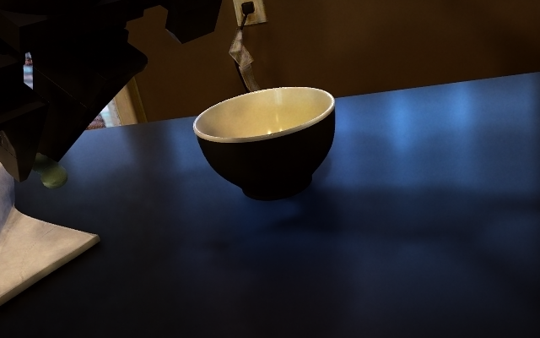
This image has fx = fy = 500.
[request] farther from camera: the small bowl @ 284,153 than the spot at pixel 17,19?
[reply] yes
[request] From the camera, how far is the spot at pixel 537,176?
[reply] From the lens, the spot at pixel 537,176 is about 357 millimetres away.
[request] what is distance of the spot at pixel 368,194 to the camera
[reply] In camera coordinates, the spot at pixel 368,194 has a depth of 375 millimetres.
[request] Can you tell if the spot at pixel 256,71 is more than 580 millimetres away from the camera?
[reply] yes
